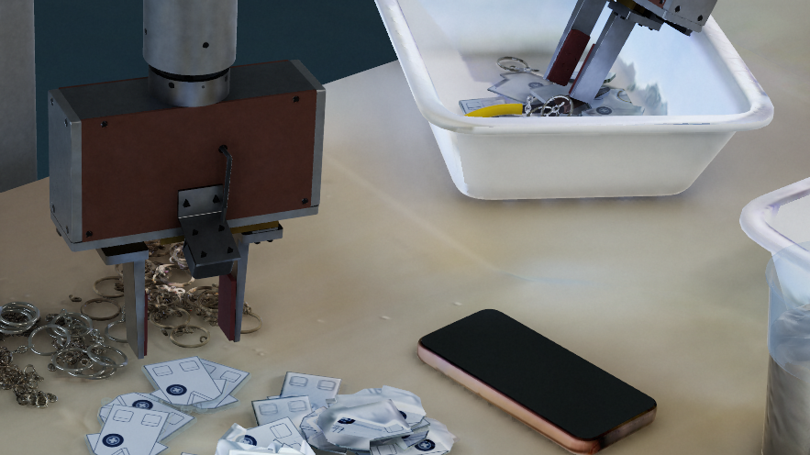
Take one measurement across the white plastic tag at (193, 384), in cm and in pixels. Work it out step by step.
Real size: about 4.9 cm
Opposite edges: (149, 392), (227, 378)
Apparent size = sqrt((227 - 149)^2 + (392 - 378)^2) = 79 px
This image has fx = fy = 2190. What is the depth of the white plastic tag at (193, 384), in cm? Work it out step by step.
Depth = focal length * real size / apparent size = 2190 * 4.9 / 79 = 135.8 cm
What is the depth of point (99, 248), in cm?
124.9
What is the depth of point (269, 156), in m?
1.268
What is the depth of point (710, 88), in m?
1.626
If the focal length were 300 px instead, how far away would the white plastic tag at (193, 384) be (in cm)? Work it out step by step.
Depth = focal length * real size / apparent size = 300 * 4.9 / 79 = 18.6 cm
